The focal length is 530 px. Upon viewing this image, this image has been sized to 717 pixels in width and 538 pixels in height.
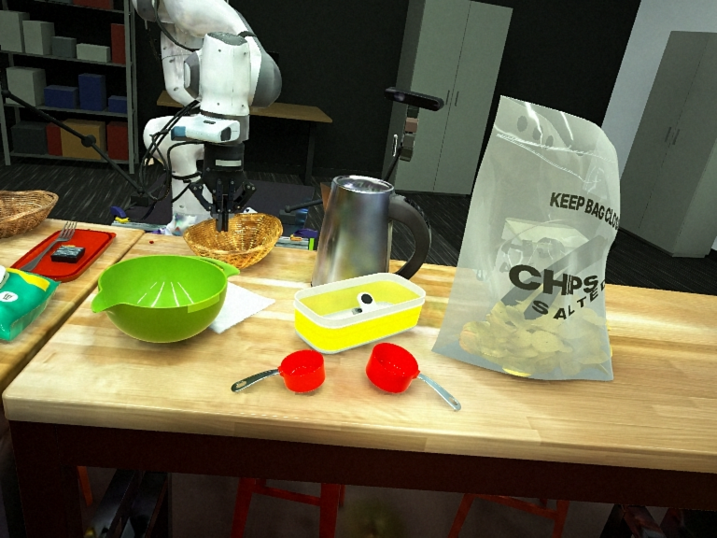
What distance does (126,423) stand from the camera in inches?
27.37

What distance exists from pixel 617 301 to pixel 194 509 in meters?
1.39

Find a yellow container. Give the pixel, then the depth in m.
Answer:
[405,300], 1.002 m

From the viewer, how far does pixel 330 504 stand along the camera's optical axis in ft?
4.70

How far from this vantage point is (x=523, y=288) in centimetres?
80.3

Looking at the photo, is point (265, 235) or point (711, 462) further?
point (265, 235)

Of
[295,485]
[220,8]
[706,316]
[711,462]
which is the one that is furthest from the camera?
[295,485]

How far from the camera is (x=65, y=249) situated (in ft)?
3.31

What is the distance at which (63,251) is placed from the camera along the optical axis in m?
1.00

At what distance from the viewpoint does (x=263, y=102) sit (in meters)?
1.06

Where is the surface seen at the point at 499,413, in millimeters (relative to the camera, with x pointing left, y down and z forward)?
(-204, 210, 778)

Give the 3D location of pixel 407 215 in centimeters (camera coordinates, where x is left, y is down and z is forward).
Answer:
(-9.0, -9.9, 98.3)

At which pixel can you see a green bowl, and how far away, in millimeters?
(195, 287), 913 millimeters

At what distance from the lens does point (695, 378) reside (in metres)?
0.95

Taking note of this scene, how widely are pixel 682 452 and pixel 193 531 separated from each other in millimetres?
1391

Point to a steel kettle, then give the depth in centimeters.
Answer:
[352,232], 97.2 centimeters

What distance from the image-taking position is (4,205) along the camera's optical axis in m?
1.17

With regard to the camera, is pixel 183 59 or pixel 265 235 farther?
pixel 183 59

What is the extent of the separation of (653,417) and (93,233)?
43.44 inches

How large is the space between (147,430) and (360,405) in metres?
0.28
